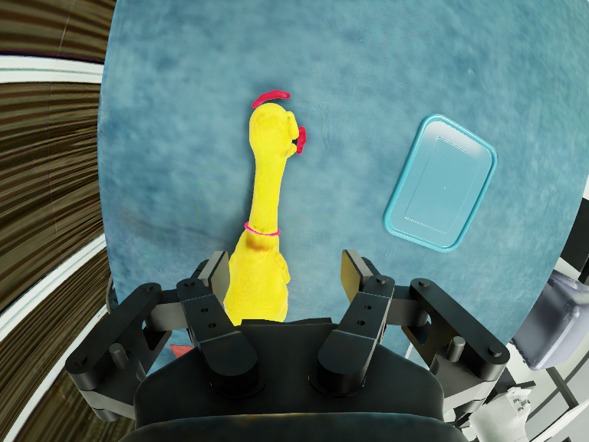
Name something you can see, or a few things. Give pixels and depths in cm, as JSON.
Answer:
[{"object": "yellow rubber chicken", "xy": [261, 301], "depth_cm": 25.5}, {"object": "teal lid", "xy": [440, 159], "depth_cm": 24.2}]

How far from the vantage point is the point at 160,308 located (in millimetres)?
96

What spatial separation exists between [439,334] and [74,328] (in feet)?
3.843

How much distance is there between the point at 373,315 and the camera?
0.076 meters

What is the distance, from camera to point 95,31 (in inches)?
13.48

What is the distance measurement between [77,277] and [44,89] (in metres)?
0.591

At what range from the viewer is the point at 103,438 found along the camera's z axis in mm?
513

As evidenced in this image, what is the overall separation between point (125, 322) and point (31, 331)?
0.809 meters

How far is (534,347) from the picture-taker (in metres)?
0.392

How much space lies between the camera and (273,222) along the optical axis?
253 mm

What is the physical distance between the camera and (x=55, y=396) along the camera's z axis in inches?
20.41

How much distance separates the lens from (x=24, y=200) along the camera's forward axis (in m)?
0.345

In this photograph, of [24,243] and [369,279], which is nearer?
[369,279]

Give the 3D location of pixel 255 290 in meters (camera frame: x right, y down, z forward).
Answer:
(-0.039, 0.069, 0.252)

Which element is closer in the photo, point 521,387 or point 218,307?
point 218,307

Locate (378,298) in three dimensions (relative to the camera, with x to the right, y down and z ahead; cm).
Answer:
(2.9, 2.7, 8.5)

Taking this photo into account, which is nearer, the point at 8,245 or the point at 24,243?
the point at 8,245

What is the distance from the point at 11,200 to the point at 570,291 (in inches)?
49.31
